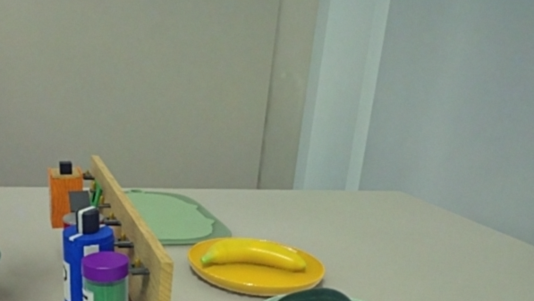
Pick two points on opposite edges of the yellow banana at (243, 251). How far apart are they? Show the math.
Physical size: about 13.6 cm
Opposite edges: (208, 249), (300, 256)
Size in the image = sqrt((300 - 208)^2 + (256 - 249)^2) = 92 px
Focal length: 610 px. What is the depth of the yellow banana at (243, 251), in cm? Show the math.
Distance from the camera = focal length * physical size / size in the image = 610 * 13.6 / 92 = 90.2 cm
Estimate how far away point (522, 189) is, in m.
1.617
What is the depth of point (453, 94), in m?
1.839
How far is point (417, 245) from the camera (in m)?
1.119
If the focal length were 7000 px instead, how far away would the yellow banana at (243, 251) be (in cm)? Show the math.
Distance from the camera = focal length * physical size / size in the image = 7000 * 13.6 / 92 = 1034.8 cm
